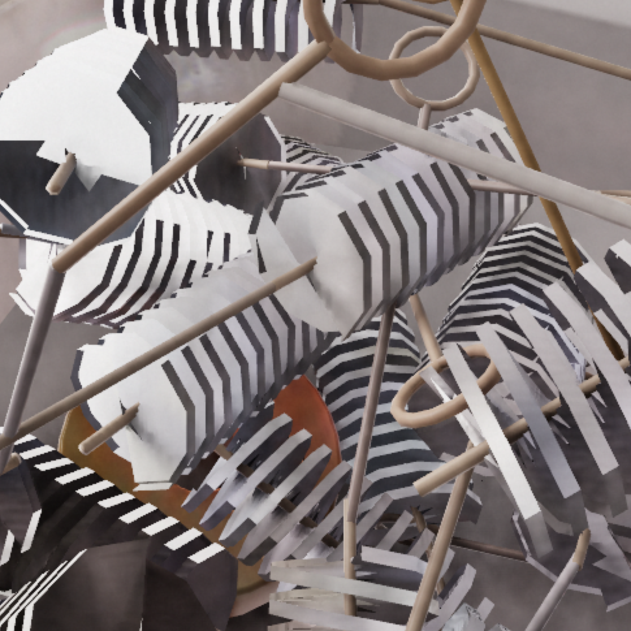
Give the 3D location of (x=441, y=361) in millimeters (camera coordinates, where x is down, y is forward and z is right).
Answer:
(4, 87, 13)

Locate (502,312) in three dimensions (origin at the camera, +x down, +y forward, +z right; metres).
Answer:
(-0.001, 0.103, 0.023)

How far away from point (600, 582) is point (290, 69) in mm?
89

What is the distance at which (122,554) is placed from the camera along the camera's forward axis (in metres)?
0.071

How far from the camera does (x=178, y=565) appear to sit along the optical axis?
10.5cm

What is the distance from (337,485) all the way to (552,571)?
0.032 meters

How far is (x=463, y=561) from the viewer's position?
143 millimetres

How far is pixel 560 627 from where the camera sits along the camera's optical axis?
0.140m

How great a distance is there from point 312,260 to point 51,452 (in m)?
0.047

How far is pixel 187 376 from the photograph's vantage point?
0.096m

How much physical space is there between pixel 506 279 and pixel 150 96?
0.174 ft

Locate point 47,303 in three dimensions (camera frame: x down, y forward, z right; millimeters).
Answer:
(-1, 64, -22)

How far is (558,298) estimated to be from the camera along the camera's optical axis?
73 mm

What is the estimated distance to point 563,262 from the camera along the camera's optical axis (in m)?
0.118

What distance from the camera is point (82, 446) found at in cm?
9.1

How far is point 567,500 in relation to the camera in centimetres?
6.8
